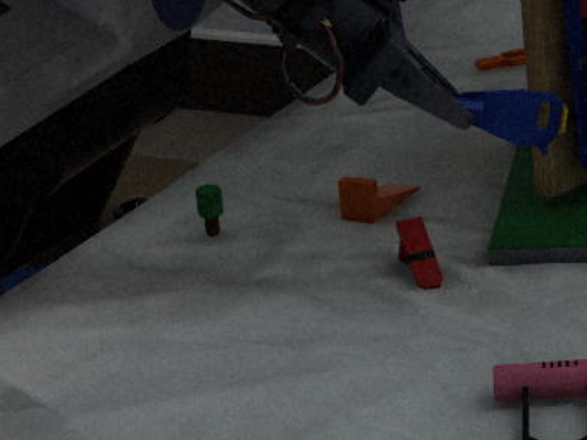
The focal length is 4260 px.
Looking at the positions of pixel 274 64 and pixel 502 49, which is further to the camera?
pixel 274 64

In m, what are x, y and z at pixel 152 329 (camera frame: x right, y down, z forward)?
(-0.094, 0.073, 2.833)

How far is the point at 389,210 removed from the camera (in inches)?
118.22

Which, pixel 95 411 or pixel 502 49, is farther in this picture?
pixel 502 49

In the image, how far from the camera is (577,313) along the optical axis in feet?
9.11

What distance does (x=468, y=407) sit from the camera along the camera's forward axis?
8.771ft

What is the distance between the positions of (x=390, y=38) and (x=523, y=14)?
0.16 metres

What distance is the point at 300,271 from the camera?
2.91 metres

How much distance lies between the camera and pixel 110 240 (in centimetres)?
301.1

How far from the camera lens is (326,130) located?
10.451 feet

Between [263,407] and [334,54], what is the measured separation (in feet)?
0.84

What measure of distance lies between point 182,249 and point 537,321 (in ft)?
1.04

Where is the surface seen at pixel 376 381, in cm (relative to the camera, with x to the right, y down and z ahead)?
(5.3, 10.2, 269.7)

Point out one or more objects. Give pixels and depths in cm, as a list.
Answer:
- wedge (367,200): 298.0 cm
- pink cylinder (528,375): 266.0 cm

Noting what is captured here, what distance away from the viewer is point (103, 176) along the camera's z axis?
3.39 metres

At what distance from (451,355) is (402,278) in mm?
162

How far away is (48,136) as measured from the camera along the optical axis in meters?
3.18
